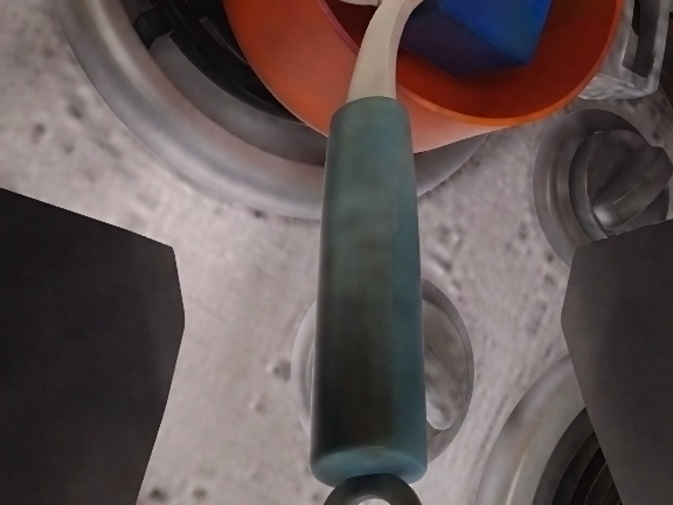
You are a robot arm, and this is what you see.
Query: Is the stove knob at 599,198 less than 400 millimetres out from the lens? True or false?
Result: True
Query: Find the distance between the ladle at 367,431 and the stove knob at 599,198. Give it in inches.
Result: Approx. 6.8 inches
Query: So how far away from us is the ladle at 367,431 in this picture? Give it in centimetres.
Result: Approx. 9.1 centimetres
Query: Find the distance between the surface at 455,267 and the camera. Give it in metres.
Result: Approx. 0.230 metres
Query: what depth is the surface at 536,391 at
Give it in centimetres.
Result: Approx. 23.4 centimetres
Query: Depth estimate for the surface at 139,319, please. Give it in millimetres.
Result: Approx. 78 millimetres
